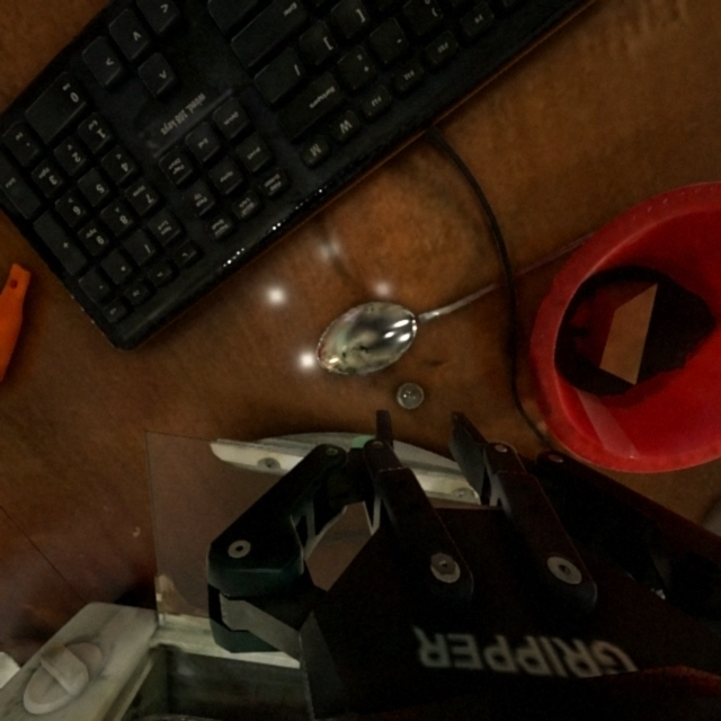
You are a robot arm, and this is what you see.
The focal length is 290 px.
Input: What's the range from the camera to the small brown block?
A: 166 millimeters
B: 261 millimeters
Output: A
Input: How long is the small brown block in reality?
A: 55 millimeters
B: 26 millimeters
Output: A
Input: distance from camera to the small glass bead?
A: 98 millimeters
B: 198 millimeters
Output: B
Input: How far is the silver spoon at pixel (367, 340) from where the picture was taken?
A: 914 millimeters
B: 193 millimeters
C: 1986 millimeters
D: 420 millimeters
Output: B
